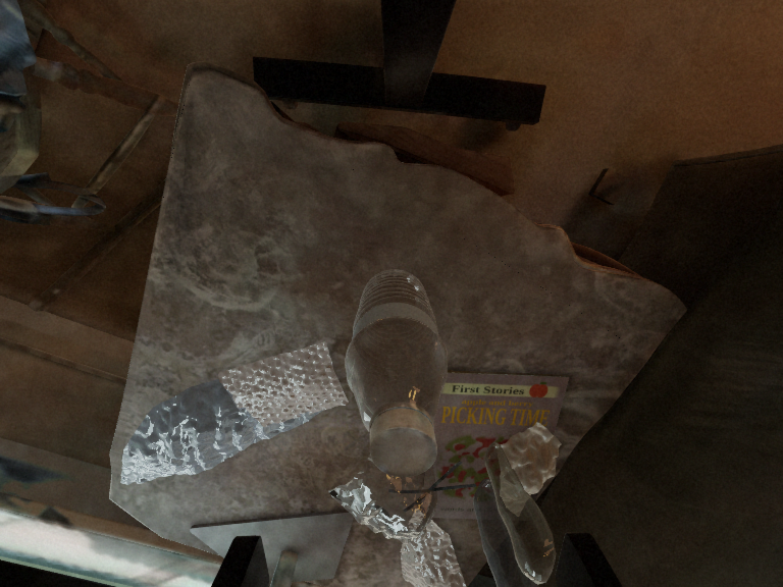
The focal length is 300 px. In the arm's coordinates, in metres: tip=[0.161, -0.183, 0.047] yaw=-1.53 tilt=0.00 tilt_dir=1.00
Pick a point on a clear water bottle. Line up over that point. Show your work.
Clear water bottle: pixel (393, 345)
Going straight down, the gripper lands at: (405, 450)
Gap right in the image ≈ -0.005 m
Gap up in the image ≈ 0.023 m
Image right, in the arm's axes = (cos(yaw), sin(yaw)) = (cos(-1.53), sin(-1.53)) = (0.041, -0.999)
Image up, in the arm's axes = (-sin(yaw), cos(yaw)) = (0.999, 0.041)
Move = gap right × image right + gap up × image up = -0.005 × (0.041, -0.999) + 0.023 × (0.999, 0.041) = (0.023, 0.006) m
New position = tip + move = (0.161, -0.183) + (0.023, 0.006) = (0.184, -0.177) m
Length of the move = √(0.023² + 0.006²) = 0.024 m
Lined up already (within 0.02 m)? 0.024 ≥ 0.02, so no
